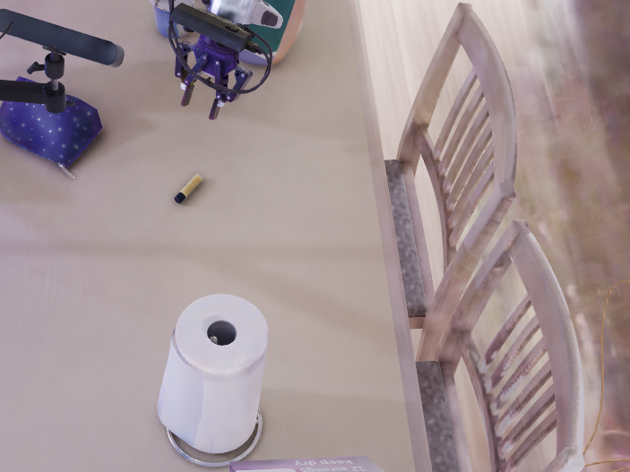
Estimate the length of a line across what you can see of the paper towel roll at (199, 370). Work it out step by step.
True size: about 14.2 cm
Edges: (166, 365), (262, 380)
Apparent size = sqrt((262 - 166)^2 + (380 - 365)^2) = 97 px
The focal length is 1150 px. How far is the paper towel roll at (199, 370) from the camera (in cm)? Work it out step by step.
Depth = focal length * true size / apparent size = 1150 * 14.2 / 97 = 168.4 cm
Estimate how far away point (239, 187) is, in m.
2.12
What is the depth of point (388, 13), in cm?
340.7
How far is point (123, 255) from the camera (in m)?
2.04
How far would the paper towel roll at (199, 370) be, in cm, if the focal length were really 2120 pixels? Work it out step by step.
Depth = focal length * true size / apparent size = 2120 * 14.2 / 97 = 310.4 cm
